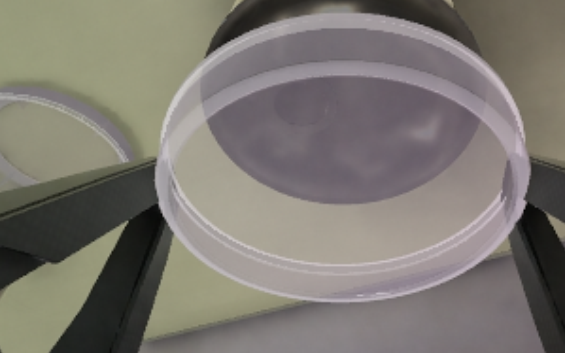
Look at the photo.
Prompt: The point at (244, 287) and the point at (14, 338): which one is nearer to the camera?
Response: The point at (244, 287) is closest.

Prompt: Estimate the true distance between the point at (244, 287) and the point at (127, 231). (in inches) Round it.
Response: It comes to 7 inches.

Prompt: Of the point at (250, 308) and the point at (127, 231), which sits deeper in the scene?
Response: That would be the point at (250, 308).

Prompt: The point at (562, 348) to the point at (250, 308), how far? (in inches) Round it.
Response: About 9 inches, straight-line.

